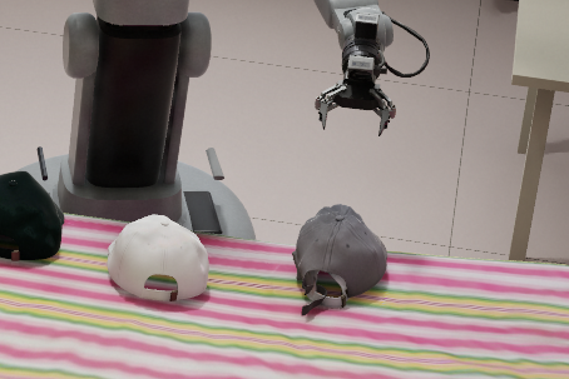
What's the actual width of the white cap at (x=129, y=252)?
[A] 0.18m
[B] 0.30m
[A] 0.18m
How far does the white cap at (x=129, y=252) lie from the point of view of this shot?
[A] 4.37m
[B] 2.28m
[A] 4.37m
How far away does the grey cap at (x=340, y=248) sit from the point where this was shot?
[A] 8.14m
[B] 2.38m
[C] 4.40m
[C] 4.40m
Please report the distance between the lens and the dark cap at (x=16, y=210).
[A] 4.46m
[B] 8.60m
[A] 4.46m
